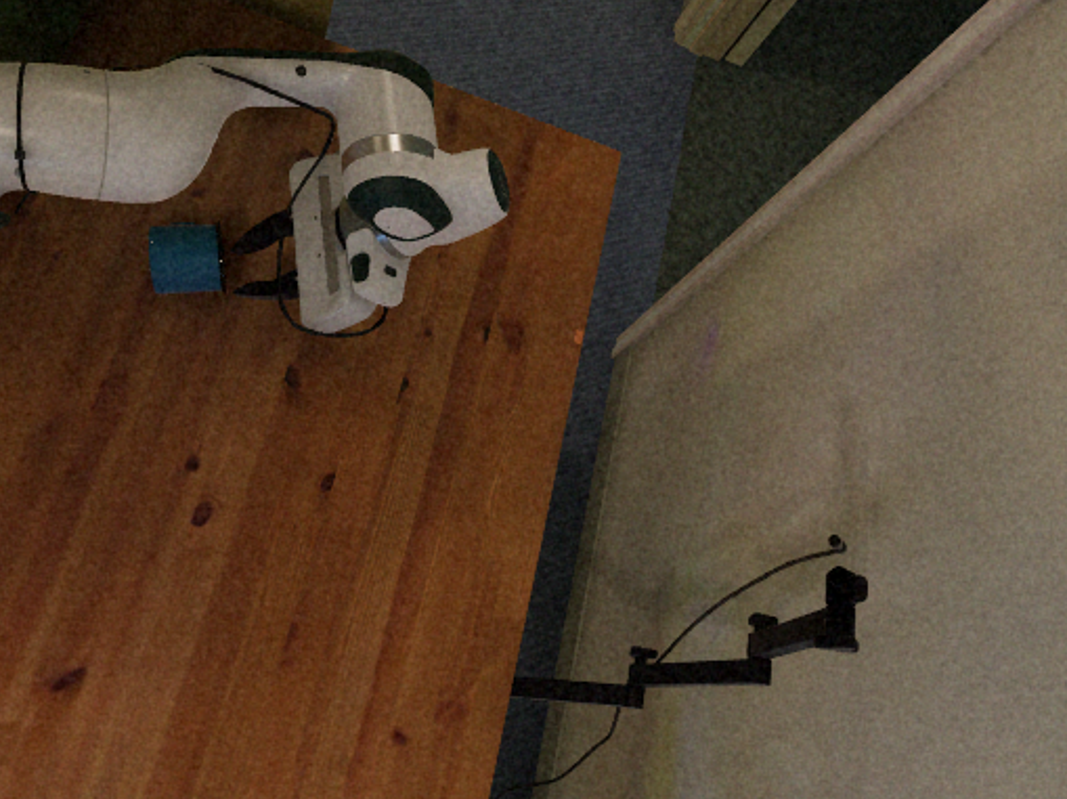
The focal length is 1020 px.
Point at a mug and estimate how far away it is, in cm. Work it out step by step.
Location: (193, 244)
Endpoints: (187, 222), (187, 293)
Size in pixels = 293 - 222 = 71 px
Actual size ≈ 8.3 cm
Distance = focal length × actual size / size in pixels = 1020 × 8.3 / 71 = 119.2 cm
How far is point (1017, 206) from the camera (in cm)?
106.9
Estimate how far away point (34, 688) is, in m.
1.06
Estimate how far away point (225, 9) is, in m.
1.39
